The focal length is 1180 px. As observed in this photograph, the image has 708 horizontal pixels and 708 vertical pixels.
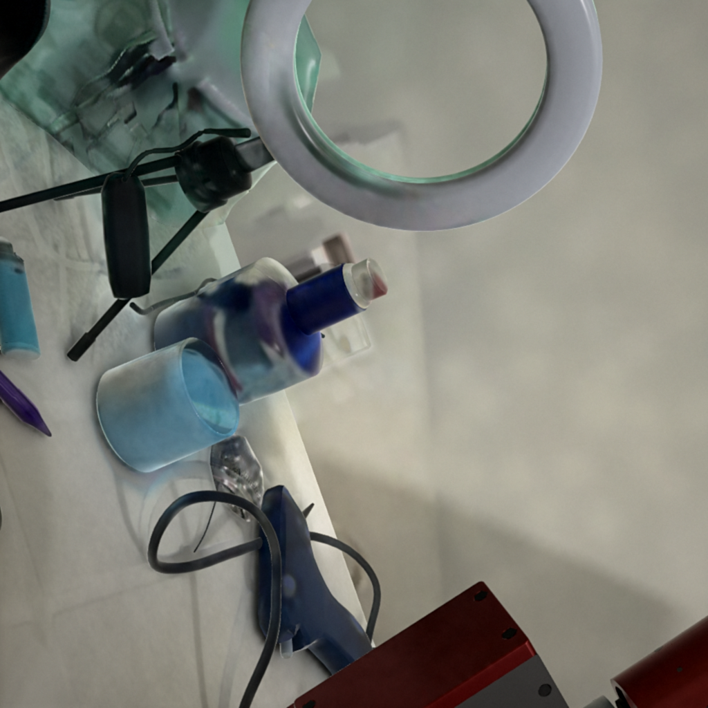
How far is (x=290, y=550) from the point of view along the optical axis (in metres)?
0.70

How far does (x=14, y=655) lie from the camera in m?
0.49

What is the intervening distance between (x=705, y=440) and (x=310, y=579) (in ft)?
0.93

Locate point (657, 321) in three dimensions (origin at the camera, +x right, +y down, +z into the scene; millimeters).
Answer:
(205, -22, 798)

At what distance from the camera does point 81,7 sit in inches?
28.17

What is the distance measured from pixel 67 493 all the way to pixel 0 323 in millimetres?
87

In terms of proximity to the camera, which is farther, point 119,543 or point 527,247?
point 527,247

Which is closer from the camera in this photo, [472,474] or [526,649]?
[526,649]

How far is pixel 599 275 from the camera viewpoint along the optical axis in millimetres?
813

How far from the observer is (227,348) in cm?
66.5

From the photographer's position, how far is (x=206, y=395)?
2.134 ft

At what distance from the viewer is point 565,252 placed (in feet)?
2.70

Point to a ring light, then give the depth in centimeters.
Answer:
(312, 164), 55.5 centimeters

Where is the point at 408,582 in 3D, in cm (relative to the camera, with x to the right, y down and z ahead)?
(3.9, 16.6, 85.9)

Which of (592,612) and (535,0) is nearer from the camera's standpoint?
(535,0)

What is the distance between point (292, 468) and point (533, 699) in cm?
42.8

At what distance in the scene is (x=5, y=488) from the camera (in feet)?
1.74

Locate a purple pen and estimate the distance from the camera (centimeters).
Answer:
(15, 403), 54.9 centimeters

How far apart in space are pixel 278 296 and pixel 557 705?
0.35 metres
